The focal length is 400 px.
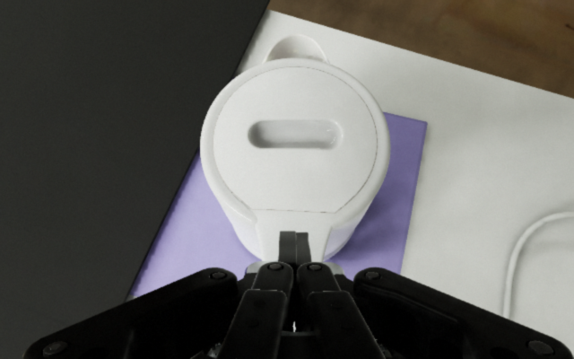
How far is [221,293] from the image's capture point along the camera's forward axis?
12.1 cm

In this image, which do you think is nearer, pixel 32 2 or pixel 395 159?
pixel 395 159

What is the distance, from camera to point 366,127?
257 mm

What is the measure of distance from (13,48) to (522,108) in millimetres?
591

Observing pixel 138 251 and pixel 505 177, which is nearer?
pixel 138 251

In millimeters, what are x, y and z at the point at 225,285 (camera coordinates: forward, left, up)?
(122, 19, -32)

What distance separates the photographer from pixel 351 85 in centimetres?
26.8

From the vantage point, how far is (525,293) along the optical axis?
399mm

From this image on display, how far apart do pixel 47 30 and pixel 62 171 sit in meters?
0.182

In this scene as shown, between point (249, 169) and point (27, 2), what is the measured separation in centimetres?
43.4

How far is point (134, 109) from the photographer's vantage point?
1.472ft

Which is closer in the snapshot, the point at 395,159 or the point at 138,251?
the point at 138,251

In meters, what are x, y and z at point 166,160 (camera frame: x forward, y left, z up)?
(0.431, 0.129, 0.021)

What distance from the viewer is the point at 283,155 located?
24.8cm

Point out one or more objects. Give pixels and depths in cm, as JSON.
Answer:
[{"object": "kettle power cord", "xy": [530, 231], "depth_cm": 40.1}, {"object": "white kettle", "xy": [259, 154], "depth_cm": 25.0}]

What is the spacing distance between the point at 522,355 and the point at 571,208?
1.360 ft

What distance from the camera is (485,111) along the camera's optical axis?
1.492ft

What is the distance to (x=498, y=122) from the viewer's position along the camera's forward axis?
0.451 m
